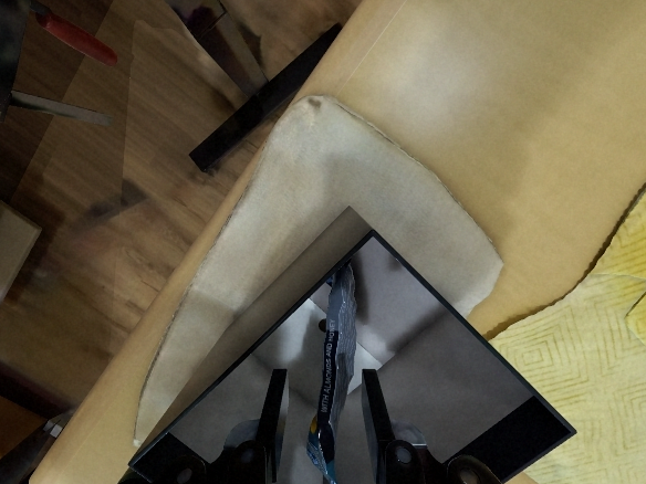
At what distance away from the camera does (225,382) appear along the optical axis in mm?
180

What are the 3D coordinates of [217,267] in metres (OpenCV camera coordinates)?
(-0.088, 0.020, 0.209)

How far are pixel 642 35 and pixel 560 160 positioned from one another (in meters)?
0.09

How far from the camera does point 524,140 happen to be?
18.4cm

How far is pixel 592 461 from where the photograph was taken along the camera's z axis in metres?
0.24

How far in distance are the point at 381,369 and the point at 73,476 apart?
0.35m

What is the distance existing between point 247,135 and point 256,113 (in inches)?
3.06

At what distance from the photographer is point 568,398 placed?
0.23 m

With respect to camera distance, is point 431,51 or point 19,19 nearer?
point 431,51

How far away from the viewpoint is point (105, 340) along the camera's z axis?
1.14 meters

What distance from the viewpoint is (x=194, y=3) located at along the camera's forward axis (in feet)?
1.36

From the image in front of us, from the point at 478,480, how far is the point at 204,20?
0.68 m

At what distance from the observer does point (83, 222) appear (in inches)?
39.87

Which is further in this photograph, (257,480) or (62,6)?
(62,6)

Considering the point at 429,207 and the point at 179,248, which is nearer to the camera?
the point at 429,207

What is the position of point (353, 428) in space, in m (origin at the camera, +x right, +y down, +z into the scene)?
(0.023, 0.139, 0.194)

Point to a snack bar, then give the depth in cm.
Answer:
[343, 365], 16.3 cm

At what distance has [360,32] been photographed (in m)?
0.17
